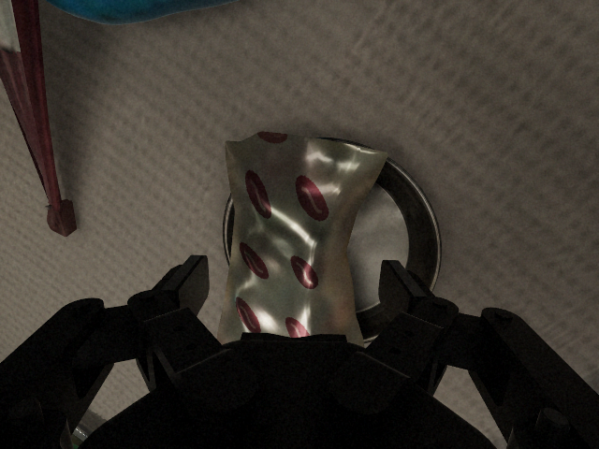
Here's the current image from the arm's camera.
Taking depth into account, the surface at (498,336) and the surface at (337,197) are 0.087 m apart.
Relative to the camera, the surface at (112,21) sits at a depth of 0.170 m.
The z-distance from the camera to the surface at (24,431) is 0.061 m.
The distance between the lens and the shiny packet at (304,190) is 0.153 m.
